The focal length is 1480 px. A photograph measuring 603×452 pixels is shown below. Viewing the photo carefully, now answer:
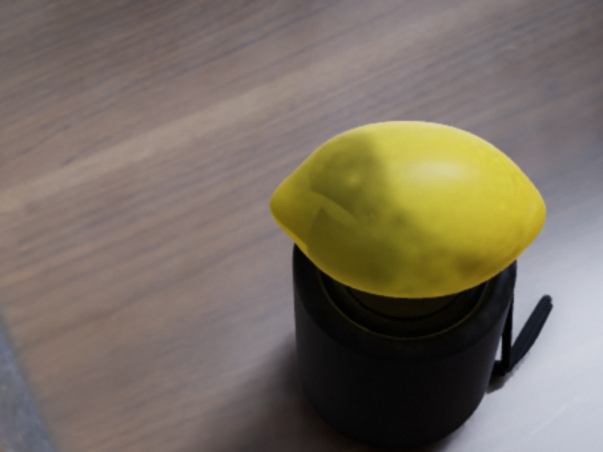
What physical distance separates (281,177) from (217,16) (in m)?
0.092

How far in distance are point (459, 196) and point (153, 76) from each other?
0.248 meters

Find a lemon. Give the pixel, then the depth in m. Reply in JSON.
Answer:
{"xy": [389, 213], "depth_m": 0.475}

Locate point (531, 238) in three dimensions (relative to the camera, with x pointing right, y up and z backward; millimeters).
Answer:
(77, -4, -497)

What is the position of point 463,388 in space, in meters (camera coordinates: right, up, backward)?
(0.061, -0.061, -0.558)

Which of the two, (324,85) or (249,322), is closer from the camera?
(249,322)

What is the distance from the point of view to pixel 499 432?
60.4cm

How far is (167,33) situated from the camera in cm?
69.6

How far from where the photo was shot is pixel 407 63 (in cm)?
68.6

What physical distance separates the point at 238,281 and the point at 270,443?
0.075 meters

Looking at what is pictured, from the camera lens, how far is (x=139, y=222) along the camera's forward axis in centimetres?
65.1

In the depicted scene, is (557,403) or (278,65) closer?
(557,403)

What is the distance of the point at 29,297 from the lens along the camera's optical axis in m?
0.635

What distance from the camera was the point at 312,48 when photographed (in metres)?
0.691

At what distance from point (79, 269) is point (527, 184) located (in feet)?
0.746

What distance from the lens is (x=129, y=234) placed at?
648 millimetres

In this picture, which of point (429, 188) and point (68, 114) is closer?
point (429, 188)

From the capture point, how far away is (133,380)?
2.022 ft
